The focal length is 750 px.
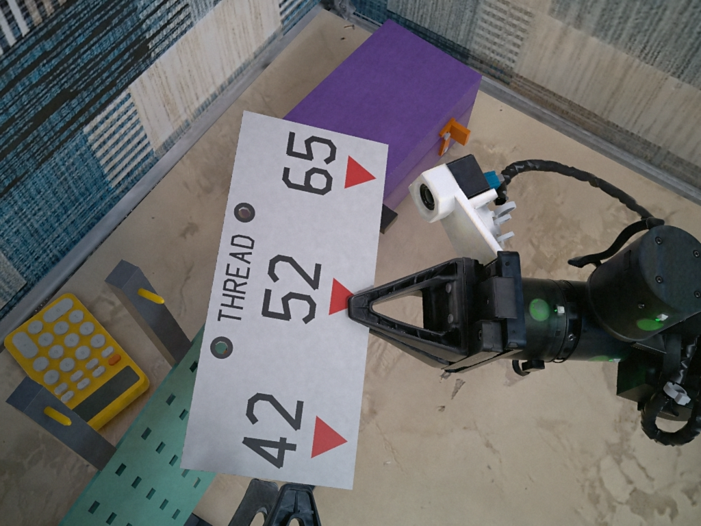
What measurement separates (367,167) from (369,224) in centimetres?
4.2

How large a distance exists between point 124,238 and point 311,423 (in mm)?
454

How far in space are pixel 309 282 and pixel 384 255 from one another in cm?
35.5

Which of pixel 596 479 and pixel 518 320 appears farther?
pixel 596 479

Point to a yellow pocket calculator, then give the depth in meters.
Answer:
(56,363), 0.751 meters

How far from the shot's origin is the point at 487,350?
0.461 metres

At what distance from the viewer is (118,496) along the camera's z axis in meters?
0.546

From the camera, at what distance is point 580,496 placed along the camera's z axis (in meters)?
0.725

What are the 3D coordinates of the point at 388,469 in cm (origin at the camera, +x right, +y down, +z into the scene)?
(3.7, 20.0, 72.8)

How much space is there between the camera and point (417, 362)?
780mm

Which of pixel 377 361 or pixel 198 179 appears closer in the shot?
pixel 377 361

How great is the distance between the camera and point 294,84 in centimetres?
94.3

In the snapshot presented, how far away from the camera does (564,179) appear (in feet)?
2.935

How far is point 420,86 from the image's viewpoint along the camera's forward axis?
82.0cm

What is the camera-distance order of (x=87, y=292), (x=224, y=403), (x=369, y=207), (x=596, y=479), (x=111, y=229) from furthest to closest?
(x=111, y=229) > (x=87, y=292) > (x=596, y=479) > (x=369, y=207) > (x=224, y=403)

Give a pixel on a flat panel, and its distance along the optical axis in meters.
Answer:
(326, 216), 0.504 meters

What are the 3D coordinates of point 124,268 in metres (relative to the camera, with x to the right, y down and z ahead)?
(-0.142, 0.004, 0.472)

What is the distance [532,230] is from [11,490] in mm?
603

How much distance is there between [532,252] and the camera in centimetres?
84.6
